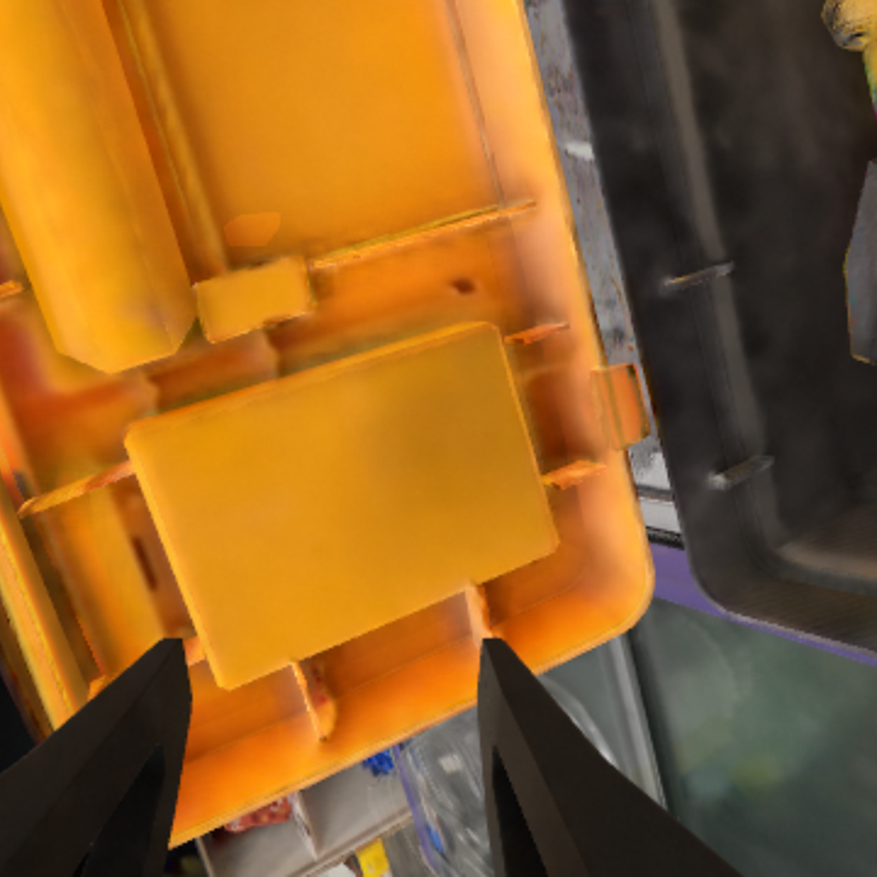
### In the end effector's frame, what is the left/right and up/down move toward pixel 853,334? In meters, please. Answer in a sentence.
It's 0.127 meters to the right and 0.019 meters up in the gripper's frame.

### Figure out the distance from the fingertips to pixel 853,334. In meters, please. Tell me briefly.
About 0.159 meters from pixel 853,334.

